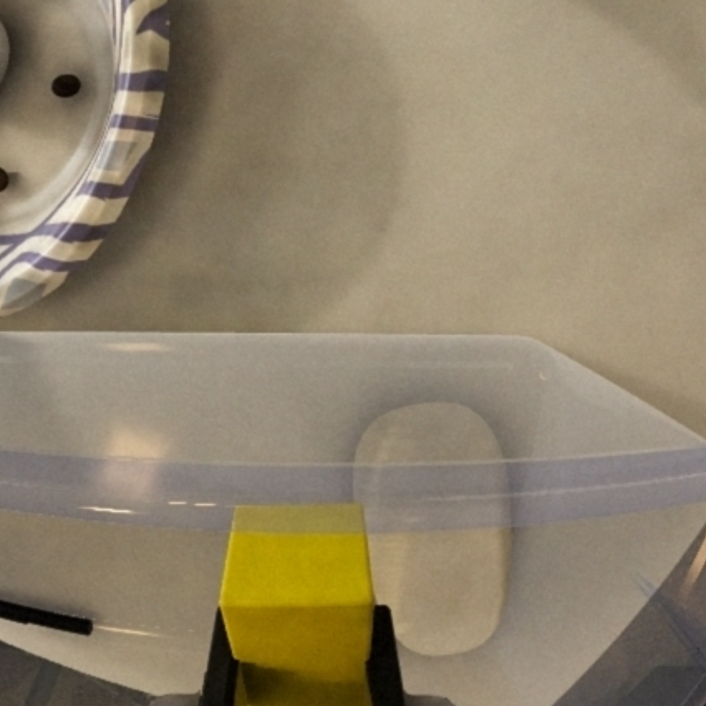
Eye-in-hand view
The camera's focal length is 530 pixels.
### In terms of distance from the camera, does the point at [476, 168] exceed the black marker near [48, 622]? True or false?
False

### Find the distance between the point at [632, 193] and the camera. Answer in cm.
17.0cm

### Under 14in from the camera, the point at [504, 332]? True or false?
True

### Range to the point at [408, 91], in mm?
154mm

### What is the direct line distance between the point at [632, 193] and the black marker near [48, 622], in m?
0.326m

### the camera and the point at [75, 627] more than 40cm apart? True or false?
False

